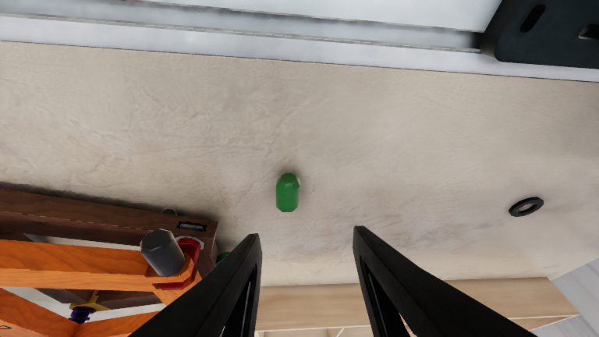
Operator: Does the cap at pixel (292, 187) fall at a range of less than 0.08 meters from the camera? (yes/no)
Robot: No
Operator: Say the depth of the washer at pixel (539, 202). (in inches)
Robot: Around 7.5 inches
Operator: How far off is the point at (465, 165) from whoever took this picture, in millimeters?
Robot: Around 161 millimeters
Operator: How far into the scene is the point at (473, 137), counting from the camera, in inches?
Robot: Around 5.7 inches
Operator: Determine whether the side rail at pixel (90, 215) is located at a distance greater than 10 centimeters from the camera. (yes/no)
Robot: Yes
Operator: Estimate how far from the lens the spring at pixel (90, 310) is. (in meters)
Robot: Around 0.244 meters
